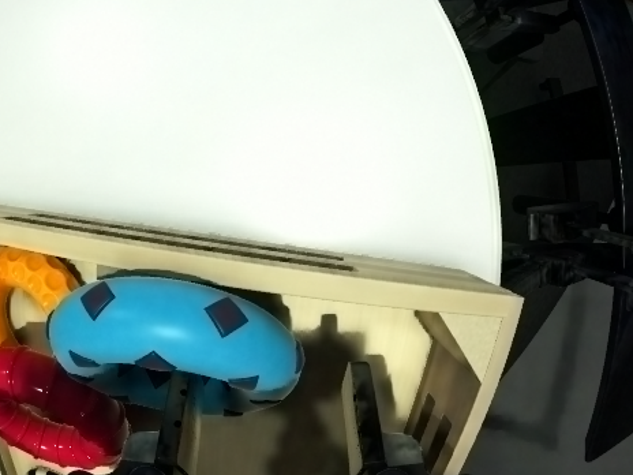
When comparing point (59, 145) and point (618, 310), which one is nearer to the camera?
point (59, 145)

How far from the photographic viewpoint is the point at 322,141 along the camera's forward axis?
15.7cm

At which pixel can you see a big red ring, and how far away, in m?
(83,429), 0.116 m

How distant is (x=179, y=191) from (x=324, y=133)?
71mm

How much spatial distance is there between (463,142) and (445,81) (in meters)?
0.032

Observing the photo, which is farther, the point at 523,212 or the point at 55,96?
the point at 523,212

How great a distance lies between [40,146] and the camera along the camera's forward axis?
142 millimetres

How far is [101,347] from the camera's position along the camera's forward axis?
81mm

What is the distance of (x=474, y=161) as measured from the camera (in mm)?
165

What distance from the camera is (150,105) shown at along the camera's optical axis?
147 millimetres

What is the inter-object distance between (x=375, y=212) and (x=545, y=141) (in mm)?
347

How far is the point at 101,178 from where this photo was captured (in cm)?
14.8

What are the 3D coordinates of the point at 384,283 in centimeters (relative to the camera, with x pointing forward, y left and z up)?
(11.1, -2.2, -1.4)

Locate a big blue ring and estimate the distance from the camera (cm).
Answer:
[262,367], 9.8 cm

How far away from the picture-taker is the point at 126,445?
0.268 feet

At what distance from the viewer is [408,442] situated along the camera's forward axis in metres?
0.092

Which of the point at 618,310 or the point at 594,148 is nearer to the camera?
the point at 618,310

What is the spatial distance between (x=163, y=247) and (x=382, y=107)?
11.5 centimetres

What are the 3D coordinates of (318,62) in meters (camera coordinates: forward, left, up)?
(0.152, -0.002, 0.082)
